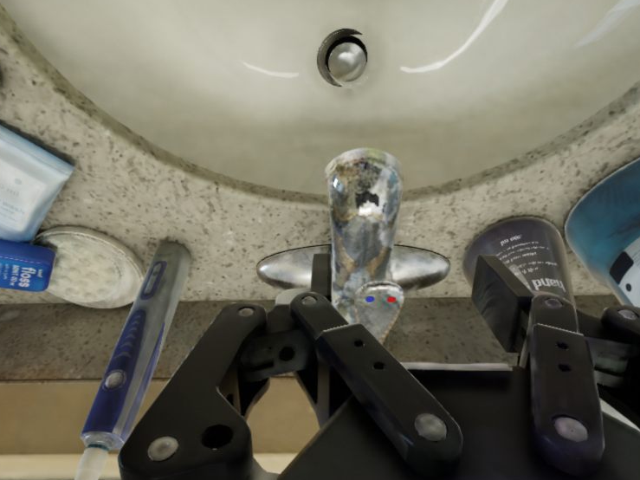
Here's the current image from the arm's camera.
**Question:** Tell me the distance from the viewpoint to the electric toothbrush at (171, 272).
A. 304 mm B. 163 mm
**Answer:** A.

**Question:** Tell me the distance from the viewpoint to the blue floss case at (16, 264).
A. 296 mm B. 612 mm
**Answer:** A.

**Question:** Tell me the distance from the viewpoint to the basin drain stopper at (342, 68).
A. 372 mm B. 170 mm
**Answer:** A.

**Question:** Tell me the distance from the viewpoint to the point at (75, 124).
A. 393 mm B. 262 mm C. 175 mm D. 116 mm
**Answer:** B.

